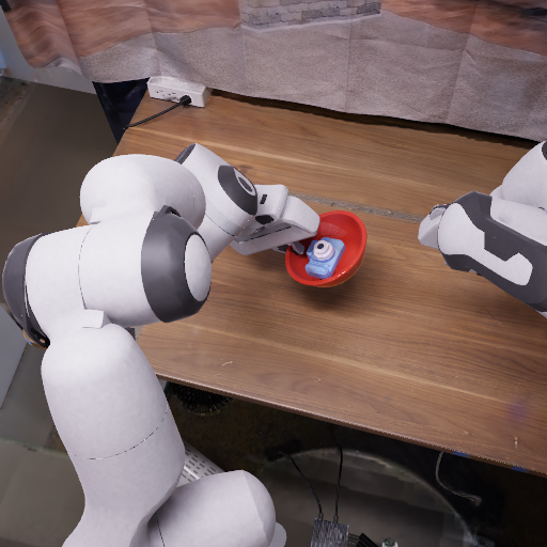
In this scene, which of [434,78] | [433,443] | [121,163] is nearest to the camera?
[121,163]

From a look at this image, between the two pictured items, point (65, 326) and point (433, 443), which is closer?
point (65, 326)

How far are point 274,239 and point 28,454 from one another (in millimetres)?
1300

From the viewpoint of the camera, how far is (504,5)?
1.168 m

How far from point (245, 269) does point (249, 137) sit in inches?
14.03

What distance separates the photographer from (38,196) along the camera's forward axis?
100.27 inches

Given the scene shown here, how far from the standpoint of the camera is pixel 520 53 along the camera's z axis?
1.245 meters

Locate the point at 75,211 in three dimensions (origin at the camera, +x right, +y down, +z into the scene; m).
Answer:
(-0.754, -0.238, 2.506)

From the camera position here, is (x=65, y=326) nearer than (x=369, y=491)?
Yes

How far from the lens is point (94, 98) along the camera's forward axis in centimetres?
280.1

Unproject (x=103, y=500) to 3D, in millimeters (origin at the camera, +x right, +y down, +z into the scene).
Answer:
(-171, 228, 661)

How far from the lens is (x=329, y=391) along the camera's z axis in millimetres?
1209

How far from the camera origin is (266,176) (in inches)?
57.68

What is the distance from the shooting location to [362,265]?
4.406ft

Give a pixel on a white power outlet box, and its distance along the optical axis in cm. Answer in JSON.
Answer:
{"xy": [198, 94], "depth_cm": 153.7}

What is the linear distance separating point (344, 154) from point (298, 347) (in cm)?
48.8

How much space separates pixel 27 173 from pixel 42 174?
0.201 ft

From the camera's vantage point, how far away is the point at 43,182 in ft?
8.467
